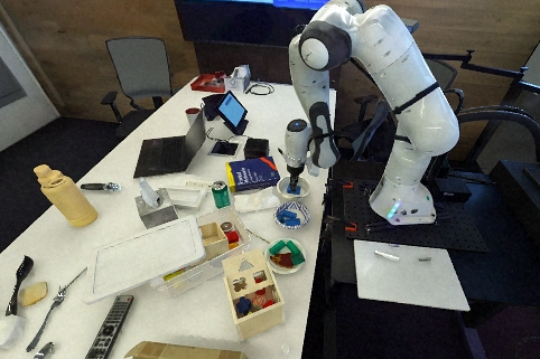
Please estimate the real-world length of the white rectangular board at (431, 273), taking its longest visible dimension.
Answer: 0.296 meters or so.
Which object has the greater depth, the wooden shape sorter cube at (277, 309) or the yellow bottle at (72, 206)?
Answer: The yellow bottle, I'd say.
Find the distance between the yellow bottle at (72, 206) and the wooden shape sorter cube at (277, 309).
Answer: They're about 0.856 meters apart.
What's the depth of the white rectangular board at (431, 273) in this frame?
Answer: 0.745 meters or so.
